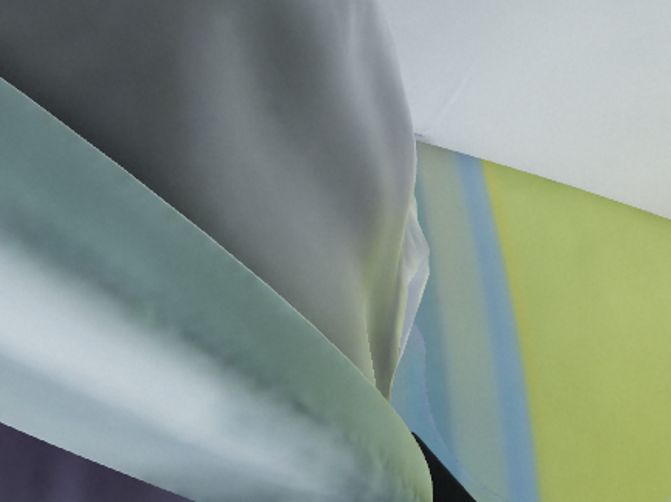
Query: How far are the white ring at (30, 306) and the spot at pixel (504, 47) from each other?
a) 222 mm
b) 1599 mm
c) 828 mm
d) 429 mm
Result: d
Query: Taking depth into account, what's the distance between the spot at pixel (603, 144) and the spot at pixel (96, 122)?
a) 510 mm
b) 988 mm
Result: a
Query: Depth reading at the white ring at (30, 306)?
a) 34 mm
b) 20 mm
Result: b
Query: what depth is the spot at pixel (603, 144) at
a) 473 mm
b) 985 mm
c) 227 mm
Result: a
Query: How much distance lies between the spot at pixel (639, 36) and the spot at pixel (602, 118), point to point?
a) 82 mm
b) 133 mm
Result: a
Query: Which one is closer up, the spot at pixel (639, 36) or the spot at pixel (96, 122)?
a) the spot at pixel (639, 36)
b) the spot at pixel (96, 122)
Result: b
